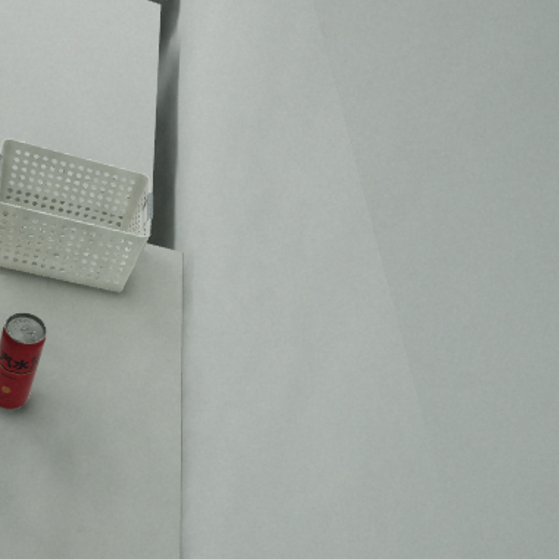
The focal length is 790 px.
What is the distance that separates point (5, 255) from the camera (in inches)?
49.87

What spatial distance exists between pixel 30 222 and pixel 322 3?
546 millimetres

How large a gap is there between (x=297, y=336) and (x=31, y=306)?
1.950ft

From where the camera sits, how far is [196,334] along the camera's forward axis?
49.17 inches

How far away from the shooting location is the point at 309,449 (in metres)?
0.73

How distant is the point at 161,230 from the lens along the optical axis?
1808 mm

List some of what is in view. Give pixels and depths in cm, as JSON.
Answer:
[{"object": "red soda can", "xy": [18, 384], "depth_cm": 105.1}, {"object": "white basket", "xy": [66, 239], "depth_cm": 125.5}]

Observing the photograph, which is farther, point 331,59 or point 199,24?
point 199,24

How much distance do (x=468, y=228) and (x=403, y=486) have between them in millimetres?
187

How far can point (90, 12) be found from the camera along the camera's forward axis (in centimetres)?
206.7

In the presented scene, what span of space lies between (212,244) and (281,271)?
15.04 inches

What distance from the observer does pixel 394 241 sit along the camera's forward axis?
26.43 inches

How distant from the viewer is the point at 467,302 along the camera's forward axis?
0.55 m

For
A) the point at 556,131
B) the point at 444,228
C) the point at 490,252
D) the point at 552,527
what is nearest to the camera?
the point at 552,527

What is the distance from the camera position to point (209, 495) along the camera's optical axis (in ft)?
3.21

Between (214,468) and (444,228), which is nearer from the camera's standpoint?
(444,228)

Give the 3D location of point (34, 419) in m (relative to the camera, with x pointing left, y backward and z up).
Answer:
(0.348, -1.095, -0.199)

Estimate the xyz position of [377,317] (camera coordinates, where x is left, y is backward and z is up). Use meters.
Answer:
(-0.081, -0.666, -0.032)
